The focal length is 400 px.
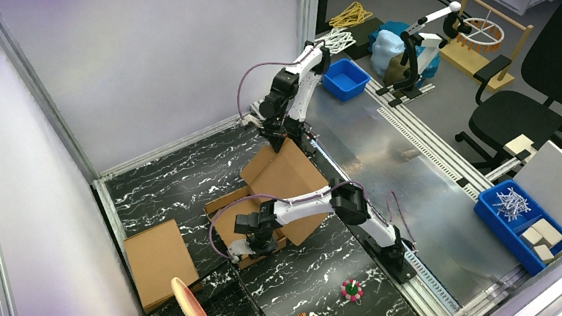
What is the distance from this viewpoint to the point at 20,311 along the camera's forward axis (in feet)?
1.316

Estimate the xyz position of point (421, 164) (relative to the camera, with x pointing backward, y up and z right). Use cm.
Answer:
(-164.4, -2.6, 58.2)

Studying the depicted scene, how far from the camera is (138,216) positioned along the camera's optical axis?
1.483 m

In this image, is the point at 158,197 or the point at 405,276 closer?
the point at 405,276

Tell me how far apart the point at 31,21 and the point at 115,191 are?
0.670 m

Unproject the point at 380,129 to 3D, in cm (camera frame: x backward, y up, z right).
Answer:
(-176.3, 12.9, 44.2)

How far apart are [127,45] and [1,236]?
1.042 m

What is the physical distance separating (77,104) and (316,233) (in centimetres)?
97.3

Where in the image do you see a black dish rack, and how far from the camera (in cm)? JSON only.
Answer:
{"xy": [219, 294], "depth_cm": 125.9}

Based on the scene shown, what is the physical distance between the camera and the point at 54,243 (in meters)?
0.660

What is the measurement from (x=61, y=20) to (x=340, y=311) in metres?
1.247

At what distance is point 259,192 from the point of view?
1465 mm

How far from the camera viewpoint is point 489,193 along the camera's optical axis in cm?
148.1

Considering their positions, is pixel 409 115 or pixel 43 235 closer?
pixel 43 235

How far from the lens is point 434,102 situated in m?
2.971

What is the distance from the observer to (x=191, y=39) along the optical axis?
1475 mm

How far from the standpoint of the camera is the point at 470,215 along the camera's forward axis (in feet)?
4.912

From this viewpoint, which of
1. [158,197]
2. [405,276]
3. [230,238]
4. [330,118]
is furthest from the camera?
[330,118]

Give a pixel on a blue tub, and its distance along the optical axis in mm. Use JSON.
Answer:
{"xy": [341, 85], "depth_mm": 1934}
